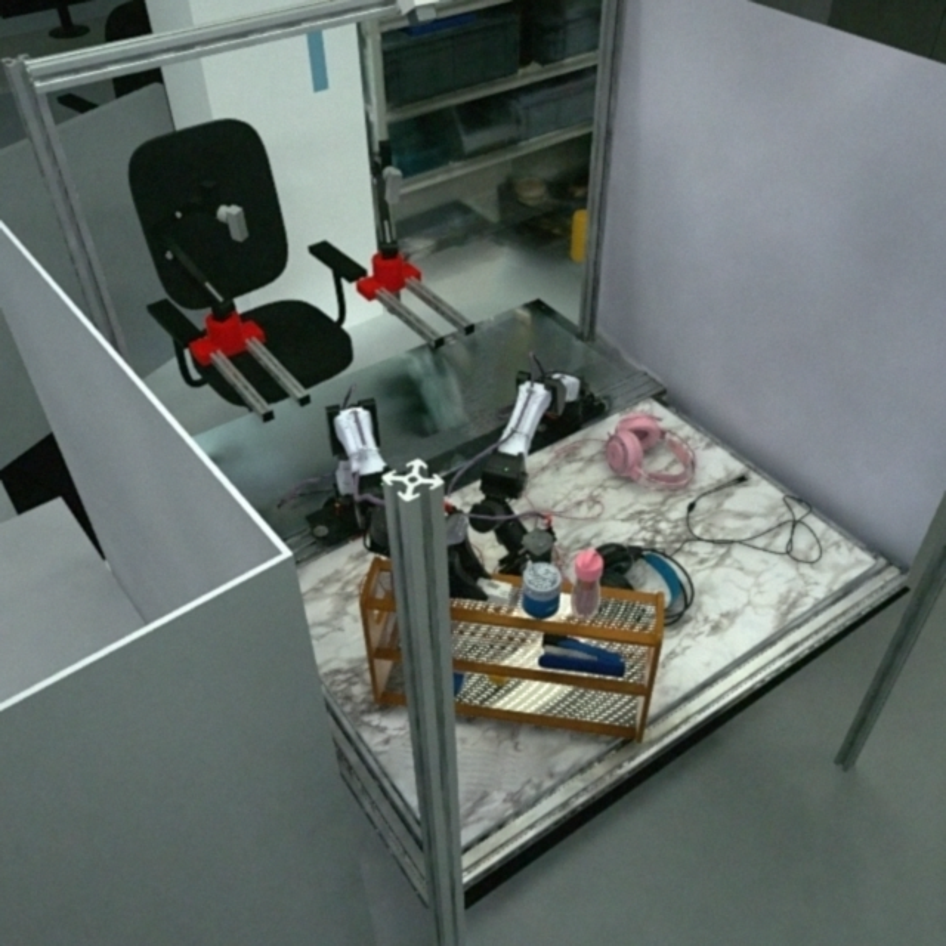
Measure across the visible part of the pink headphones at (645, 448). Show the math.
True span ~ 21.2 cm
Endpoints: (613, 433), (696, 472)
Span in pixels = sqrt((696 - 613)**2 + (472 - 433)**2) = 92 px
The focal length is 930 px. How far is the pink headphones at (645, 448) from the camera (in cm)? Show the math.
Distance = focal length * true span / span in pixels = 930 * 21.2 / 92 = 214.3 cm
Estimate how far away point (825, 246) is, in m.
1.843
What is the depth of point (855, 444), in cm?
197.2
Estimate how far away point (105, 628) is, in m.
1.889
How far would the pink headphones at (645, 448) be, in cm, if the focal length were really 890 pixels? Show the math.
Distance = focal length * true span / span in pixels = 890 * 21.2 / 92 = 205.1 cm
